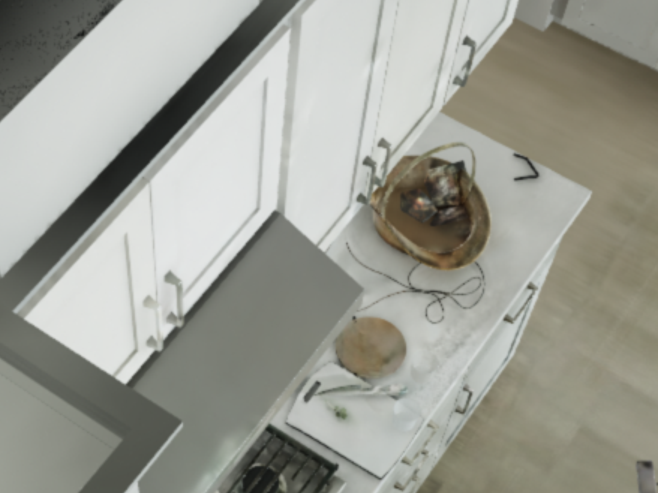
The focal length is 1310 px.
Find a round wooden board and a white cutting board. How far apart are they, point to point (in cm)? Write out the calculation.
Round wooden board: at (381, 351), depth ≈ 343.1 cm
White cutting board: at (382, 445), depth ≈ 330.2 cm
Difference in the image plane ≈ 24.4 cm
Depth difference = 343.1 − 330.2 = 12.9 cm
Distance = √(difference in the image plane² + depth difference²) = √(24.4² + 12.9²) = 27.6 cm
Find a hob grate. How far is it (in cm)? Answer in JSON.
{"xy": [321, 486], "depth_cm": 321.3}
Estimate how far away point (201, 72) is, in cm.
192.1
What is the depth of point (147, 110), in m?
1.857
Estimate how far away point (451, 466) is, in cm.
431.2
